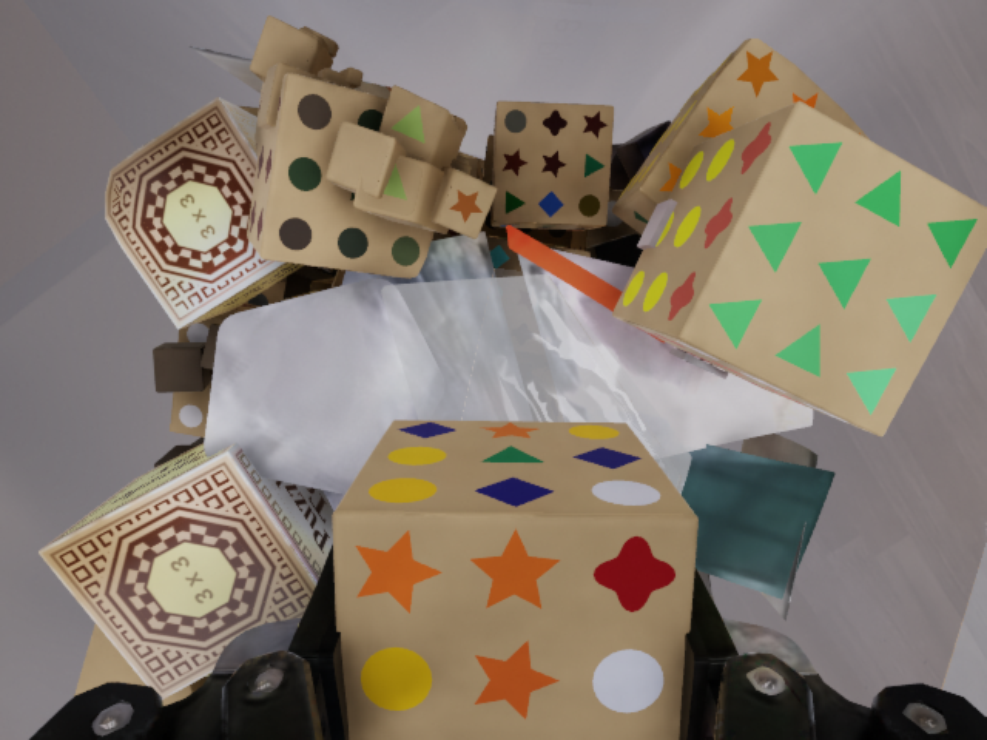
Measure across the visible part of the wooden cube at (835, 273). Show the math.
True span ≈ 7.5 cm
Opposite edges: (672, 191), (943, 327)
Span in pixels = sqrt((943 - 672)^2 + (327 - 191)^2) = 303 px
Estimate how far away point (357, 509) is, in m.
0.10
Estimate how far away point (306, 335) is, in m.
0.20
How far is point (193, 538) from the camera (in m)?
0.20
